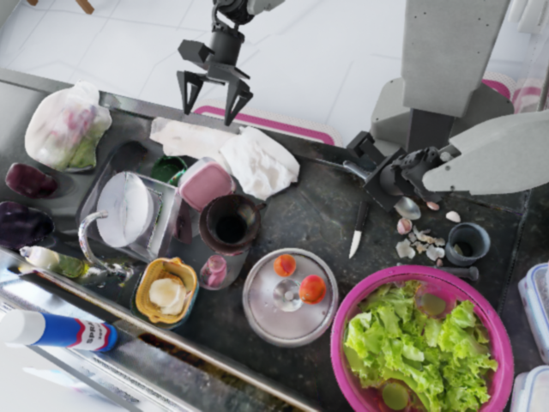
Q1. Give me the depth of the white cloth at column 244, row 155. Report lengths in inches. Roughly is fine.
A1. ~41 inches

Q2. Which has the larger distance to the camera, the small knife at column 362, row 218 or the steel spoon at column 411, row 208?
A2. the small knife

Q3. What is the distance between the large pink basin at column 431, row 294 and the white cloth at column 244, row 155, measured point to point? Report lengths in inches. Roughly is fine.
A3. ~21 inches

Q4. i need the depth for point column 452, row 148
Report lengths in inches. Roughly is fine.
A4. ~25 inches

Q5. The grey container at column 471, row 242 closer than point column 177, row 208?
A5. yes

Q6. ok so point column 148, row 201 and the large pink basin at column 431, row 294, which one is further away from the camera in this shot
A6. point column 148, row 201

